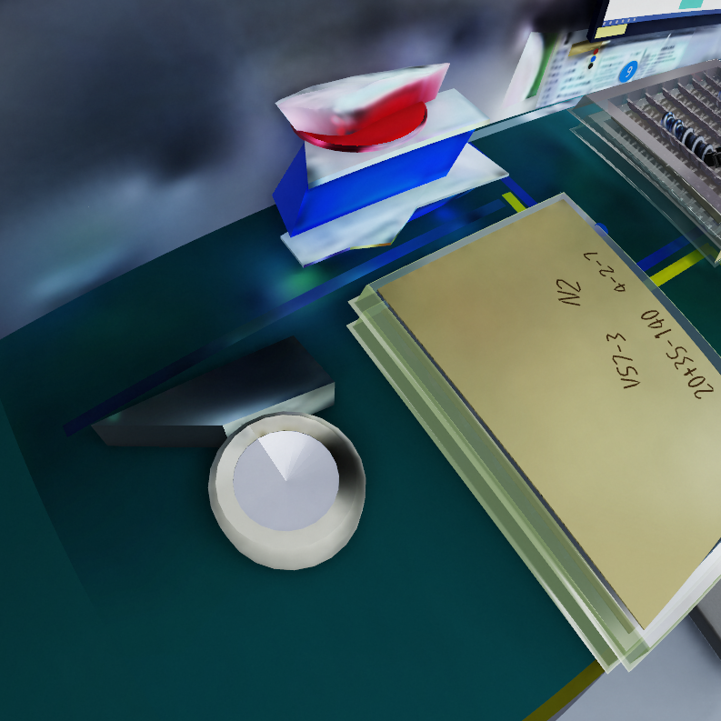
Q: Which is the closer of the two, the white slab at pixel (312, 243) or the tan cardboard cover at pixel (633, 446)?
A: the tan cardboard cover
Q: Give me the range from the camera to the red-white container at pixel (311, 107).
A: ~52.4 centimetres
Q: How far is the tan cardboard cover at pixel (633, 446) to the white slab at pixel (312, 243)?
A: ~35.1 centimetres
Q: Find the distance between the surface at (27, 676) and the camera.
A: ~41.1 centimetres
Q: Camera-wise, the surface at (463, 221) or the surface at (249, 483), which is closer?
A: the surface at (249, 483)
